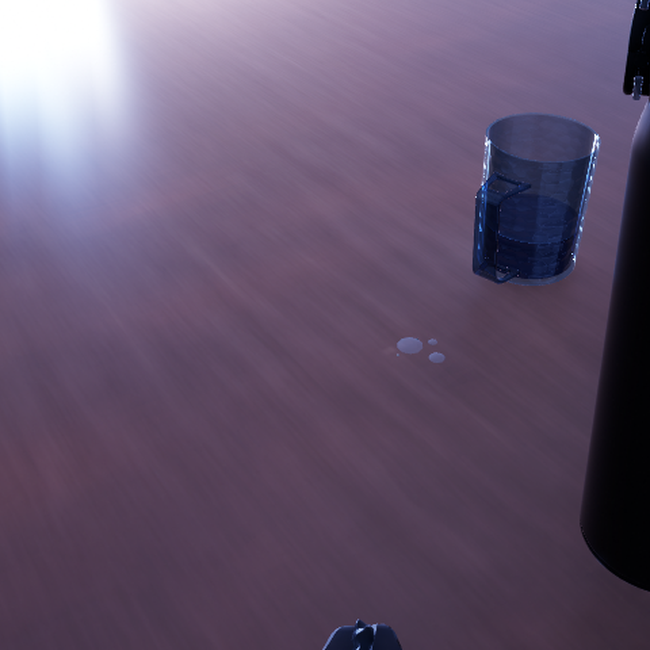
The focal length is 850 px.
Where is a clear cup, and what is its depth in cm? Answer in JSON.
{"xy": [547, 164], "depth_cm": 53.6}
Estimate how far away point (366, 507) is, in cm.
43.8
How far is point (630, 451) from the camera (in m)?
0.293
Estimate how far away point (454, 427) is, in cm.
48.5
